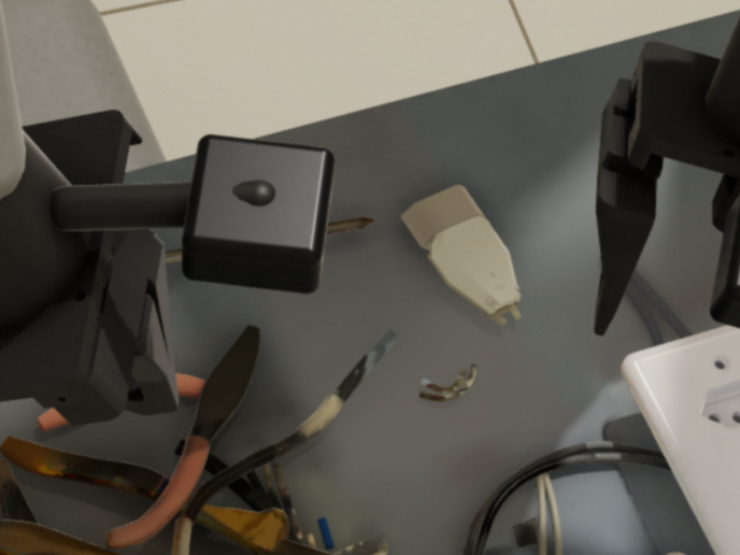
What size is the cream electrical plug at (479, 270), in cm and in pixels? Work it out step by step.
Real size ≈ 5.9 cm
Opposite edges: (428, 196), (508, 311)
Size in pixels = √((508 − 428)² + (311 − 196)²) = 140 px
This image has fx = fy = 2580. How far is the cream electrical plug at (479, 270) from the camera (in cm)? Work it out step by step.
Depth = focal length × real size / size in pixels = 2580 × 5.9 / 140 = 108.7 cm
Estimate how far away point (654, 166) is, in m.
0.887
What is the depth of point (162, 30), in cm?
201.2
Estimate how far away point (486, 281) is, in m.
1.073
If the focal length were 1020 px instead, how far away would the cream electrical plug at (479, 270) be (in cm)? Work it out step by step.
Depth = focal length × real size / size in pixels = 1020 × 5.9 / 140 = 43.0 cm
